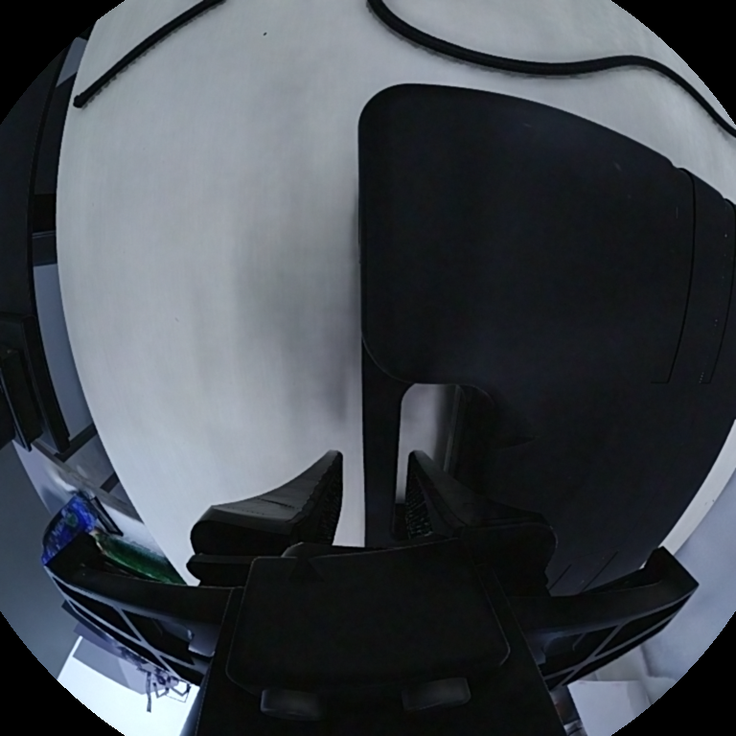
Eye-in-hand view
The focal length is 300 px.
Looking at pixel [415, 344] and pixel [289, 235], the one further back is pixel [289, 235].
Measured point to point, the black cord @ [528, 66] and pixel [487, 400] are 14.8 centimeters apart.
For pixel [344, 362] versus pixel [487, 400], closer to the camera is pixel [487, 400].
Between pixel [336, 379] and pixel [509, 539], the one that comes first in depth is pixel [509, 539].
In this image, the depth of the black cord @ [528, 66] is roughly 7.2 centimeters.
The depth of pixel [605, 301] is 6.5 centimeters.
